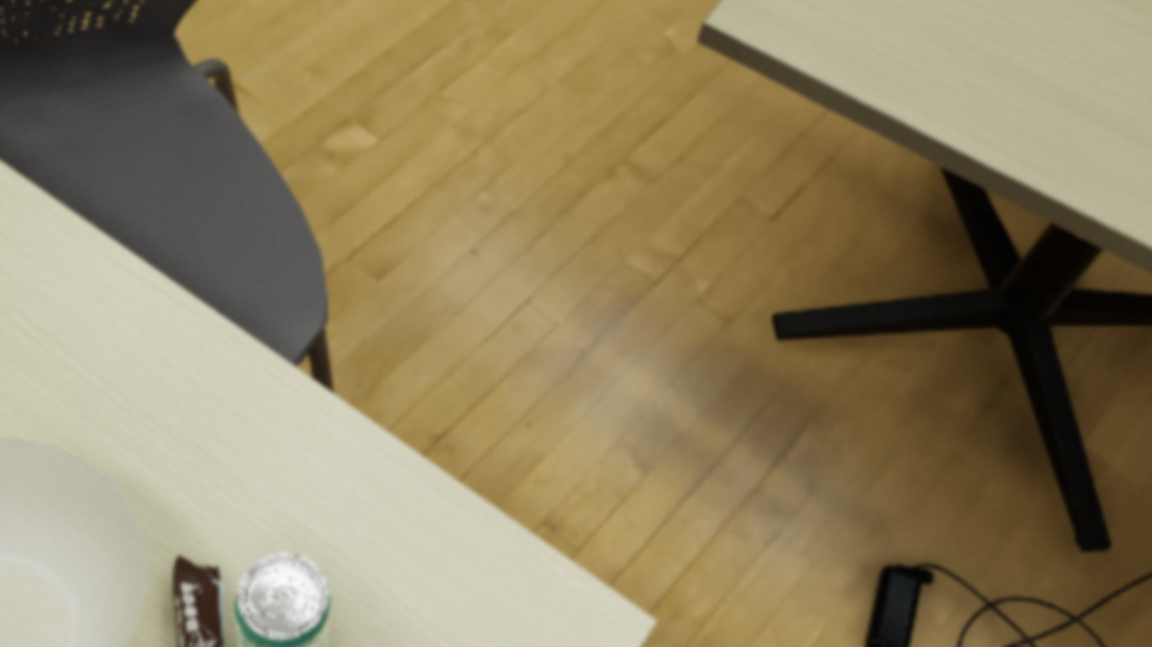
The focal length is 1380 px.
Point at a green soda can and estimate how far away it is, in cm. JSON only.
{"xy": [280, 616], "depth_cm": 82.5}
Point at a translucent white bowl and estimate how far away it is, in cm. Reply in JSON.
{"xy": [35, 597], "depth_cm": 91.7}
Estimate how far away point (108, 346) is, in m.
1.033
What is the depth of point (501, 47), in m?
2.234
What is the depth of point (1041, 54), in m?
1.329
